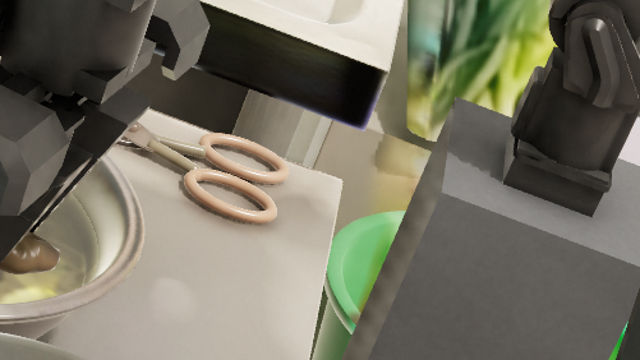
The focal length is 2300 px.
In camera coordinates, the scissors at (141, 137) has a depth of 1.31 meters.
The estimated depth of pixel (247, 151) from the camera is 1.36 meters.
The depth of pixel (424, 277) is 1.44 meters.
